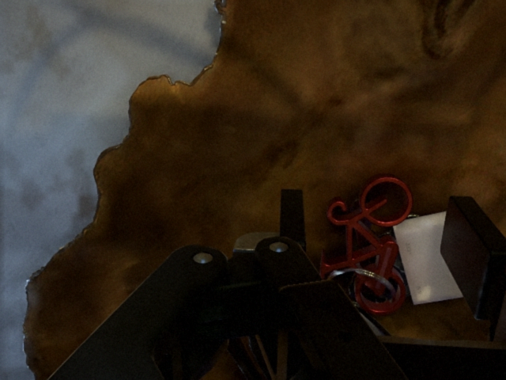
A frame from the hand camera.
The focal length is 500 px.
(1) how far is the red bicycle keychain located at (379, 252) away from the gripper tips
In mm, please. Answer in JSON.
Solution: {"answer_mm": 30}
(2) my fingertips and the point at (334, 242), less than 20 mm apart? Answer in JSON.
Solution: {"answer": false}
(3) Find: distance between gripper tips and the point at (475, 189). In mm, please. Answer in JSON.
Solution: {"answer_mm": 52}
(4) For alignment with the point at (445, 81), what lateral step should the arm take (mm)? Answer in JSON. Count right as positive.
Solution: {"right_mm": 22}
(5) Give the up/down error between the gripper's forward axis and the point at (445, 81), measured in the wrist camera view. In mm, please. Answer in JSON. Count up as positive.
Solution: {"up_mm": 43}
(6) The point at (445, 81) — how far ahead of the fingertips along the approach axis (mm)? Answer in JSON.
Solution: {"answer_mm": 13}
